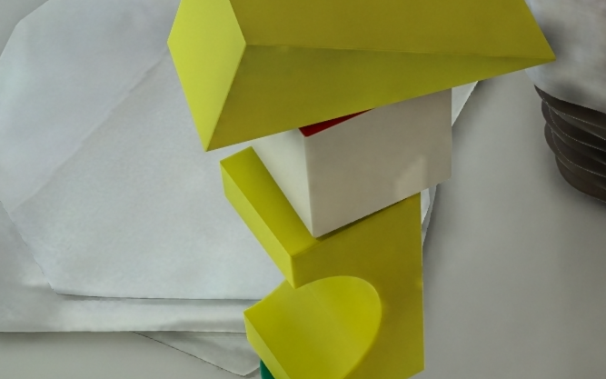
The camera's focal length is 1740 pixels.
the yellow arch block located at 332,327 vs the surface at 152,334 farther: surface at 152,334
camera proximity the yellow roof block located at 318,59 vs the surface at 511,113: yellow roof block located at 318,59
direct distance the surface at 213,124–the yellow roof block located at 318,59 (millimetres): 22
